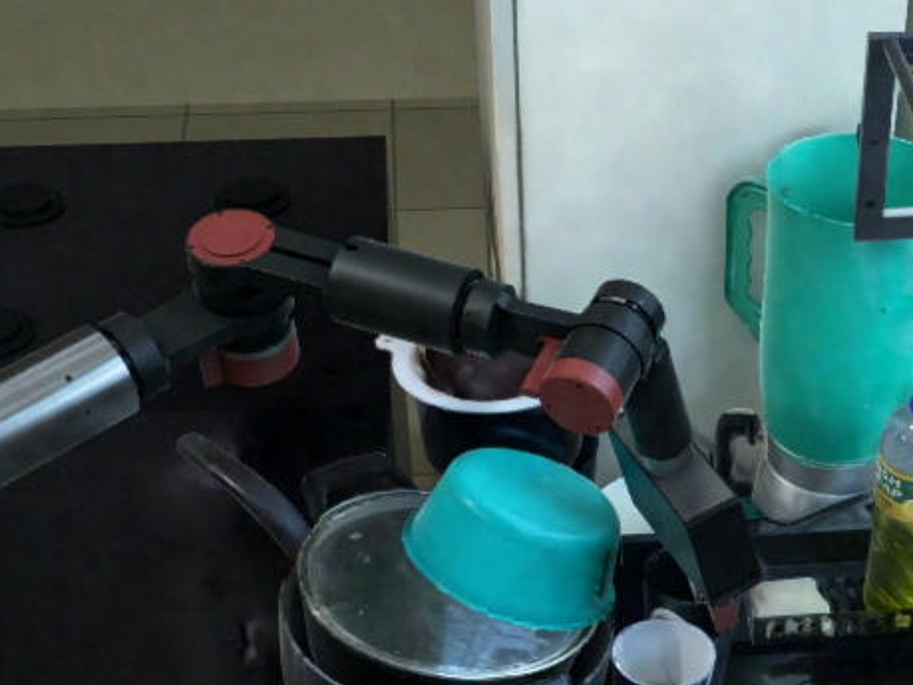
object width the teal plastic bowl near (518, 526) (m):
0.15
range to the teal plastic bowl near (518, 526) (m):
1.42
